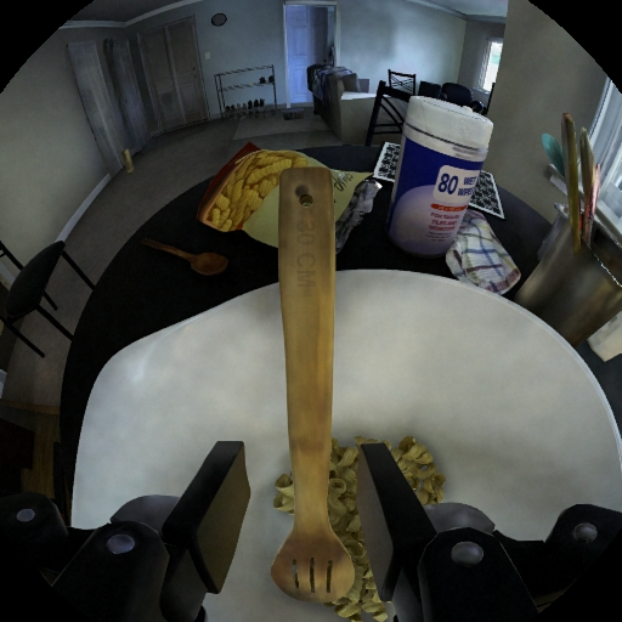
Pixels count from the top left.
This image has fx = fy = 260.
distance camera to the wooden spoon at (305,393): 4.4 inches
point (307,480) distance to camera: 4.4 inches
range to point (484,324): 4.9 inches
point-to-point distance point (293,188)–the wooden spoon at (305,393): 3.7 inches
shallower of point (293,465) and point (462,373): point (293,465)
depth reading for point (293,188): 4.4 inches
